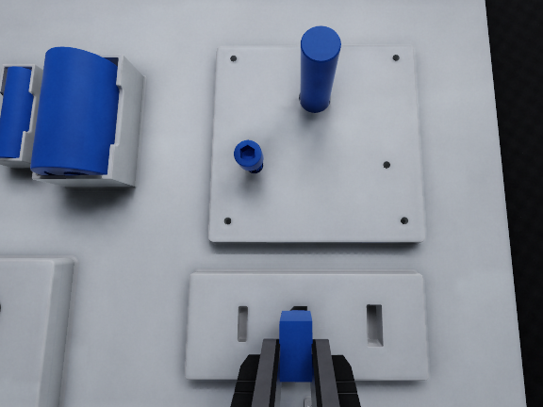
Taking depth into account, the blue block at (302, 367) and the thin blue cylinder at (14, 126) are 18.4 cm apart.
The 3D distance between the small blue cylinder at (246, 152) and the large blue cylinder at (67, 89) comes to 8.5 cm.
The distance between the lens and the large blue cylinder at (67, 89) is 13.4 cm.
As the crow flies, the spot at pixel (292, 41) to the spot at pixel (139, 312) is 17.3 cm.
